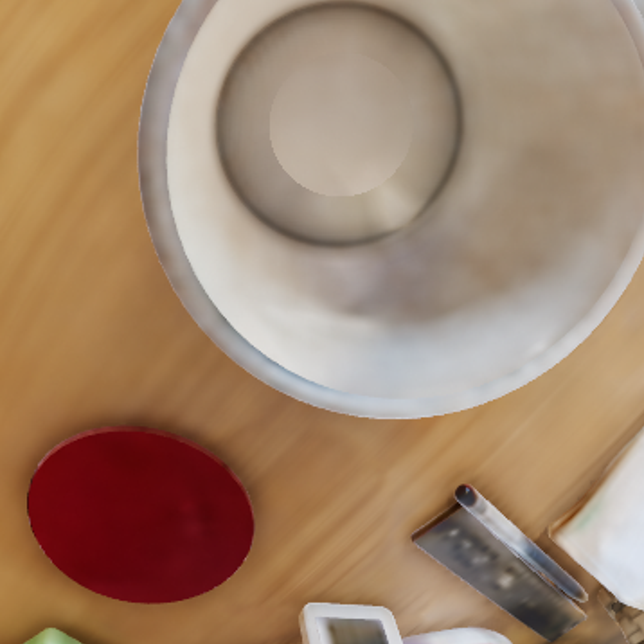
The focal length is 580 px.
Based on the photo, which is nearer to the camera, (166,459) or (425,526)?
(166,459)

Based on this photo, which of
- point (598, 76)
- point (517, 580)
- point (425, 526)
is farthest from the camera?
point (517, 580)

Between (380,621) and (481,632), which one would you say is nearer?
(380,621)

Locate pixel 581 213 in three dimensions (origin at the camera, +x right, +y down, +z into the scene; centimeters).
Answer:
(5.1, -2.2, 10.6)

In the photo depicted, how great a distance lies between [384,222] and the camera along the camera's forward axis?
164 mm

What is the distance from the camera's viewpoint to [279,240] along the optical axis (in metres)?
0.16

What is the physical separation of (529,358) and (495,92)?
74 mm

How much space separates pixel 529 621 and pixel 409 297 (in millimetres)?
219

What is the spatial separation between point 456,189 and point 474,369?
0.07 metres

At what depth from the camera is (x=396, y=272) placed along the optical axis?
146 millimetres

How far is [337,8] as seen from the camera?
0.14 metres

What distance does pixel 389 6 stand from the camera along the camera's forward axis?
13.7 centimetres

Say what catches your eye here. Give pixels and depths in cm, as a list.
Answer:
- red round coaster [171, 490]: 19.1 cm
- mug [380, 78]: 14.8 cm

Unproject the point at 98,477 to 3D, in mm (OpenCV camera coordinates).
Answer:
(-77, 52, 184)

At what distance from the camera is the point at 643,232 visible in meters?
0.09

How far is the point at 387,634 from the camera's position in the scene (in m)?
0.22

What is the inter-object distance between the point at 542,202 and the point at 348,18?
0.235 feet

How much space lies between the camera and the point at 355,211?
0.16 m
